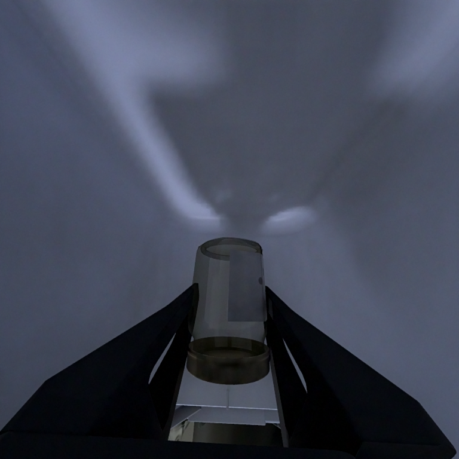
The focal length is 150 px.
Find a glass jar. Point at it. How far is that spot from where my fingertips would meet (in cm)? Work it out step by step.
Where the fingertips would meet: at (230, 292), depth ≈ 11.0 cm
Glass jar: at (227, 267), depth ≈ 8.6 cm
Forward = object depth − fingertip depth = 8.6 − 11.0 = -2.4 cm
Right of the fingertips ≈ -0.2 cm
Down from the fingertips ≈ -2.3 cm
Straight-line distance = √(forward² + right² + down²) = √((-2.4)² + (-0.2)² + (-2.3)²) = 3.3 cm
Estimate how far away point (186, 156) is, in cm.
8.6
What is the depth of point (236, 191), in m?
0.113
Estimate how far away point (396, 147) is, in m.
0.061
